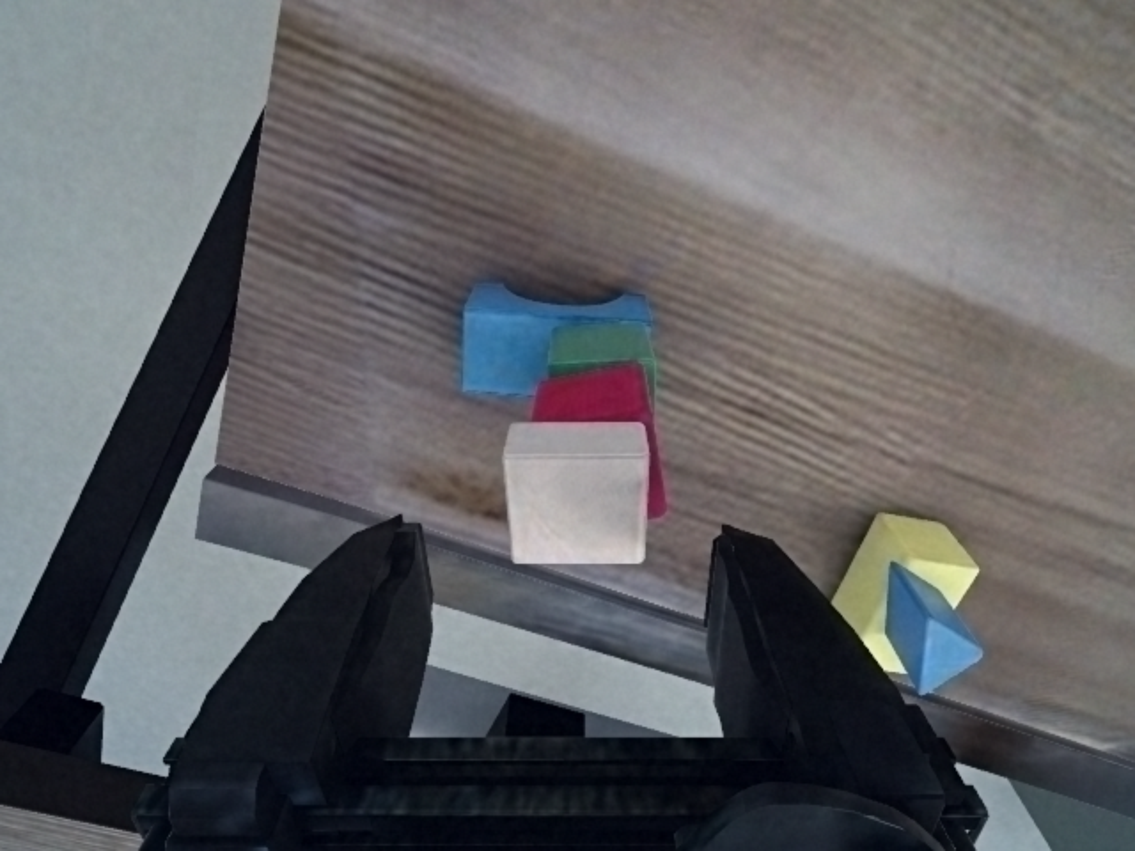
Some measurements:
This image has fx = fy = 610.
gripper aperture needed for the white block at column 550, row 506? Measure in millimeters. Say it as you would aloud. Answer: thirty millimetres
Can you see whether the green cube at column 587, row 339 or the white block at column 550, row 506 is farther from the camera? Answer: the green cube
